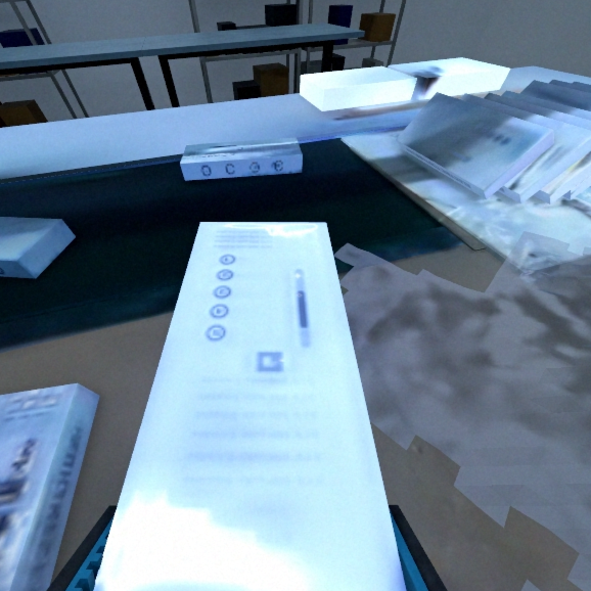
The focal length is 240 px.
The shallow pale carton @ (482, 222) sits 439 millimetres from the gripper's fingertips.
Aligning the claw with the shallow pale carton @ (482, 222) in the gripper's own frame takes 294 millimetres to the right and 151 millimetres up.
